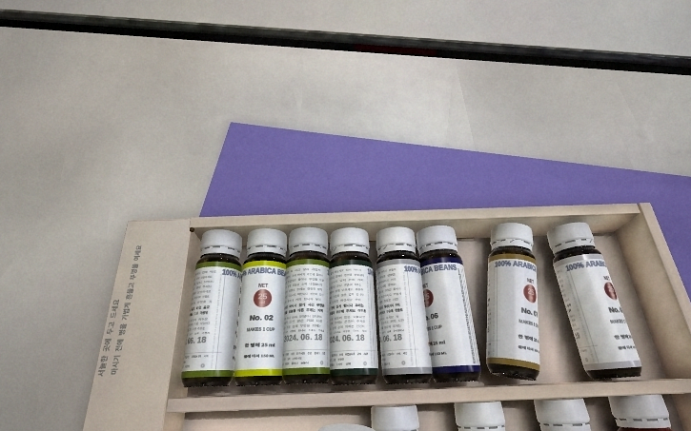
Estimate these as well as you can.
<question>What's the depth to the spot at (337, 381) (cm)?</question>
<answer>17.9 centimeters.</answer>
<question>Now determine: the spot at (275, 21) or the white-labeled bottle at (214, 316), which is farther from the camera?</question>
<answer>The spot at (275, 21) is further.</answer>
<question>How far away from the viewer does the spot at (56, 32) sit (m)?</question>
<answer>That's 0.305 meters.</answer>
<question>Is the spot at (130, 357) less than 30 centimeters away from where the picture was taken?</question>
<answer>yes</answer>
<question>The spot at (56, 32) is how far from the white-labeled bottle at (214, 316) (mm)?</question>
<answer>They're about 281 millimeters apart.</answer>
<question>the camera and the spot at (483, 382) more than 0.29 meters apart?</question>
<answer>no</answer>
